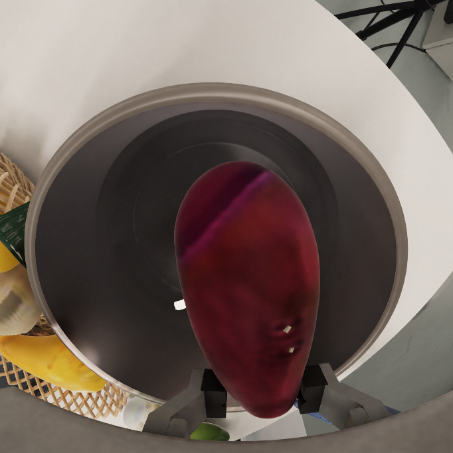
Please say if the tan wicker basket located at (120, 404) is on the left or right of the tool. Tell me briefly.
Answer: From what I can see, left.
Tool frame: the tan wicker basket located at (120, 404)'s up/down offset from the tool axis? (in millimeters) Tell me briefly.
Answer: Offset is 92 mm down.
What's the remaining forward stroke to the tan wicker basket located at (120, 404)? (in millimeters) Tell me briefly.
Answer: Roughly 49 mm.
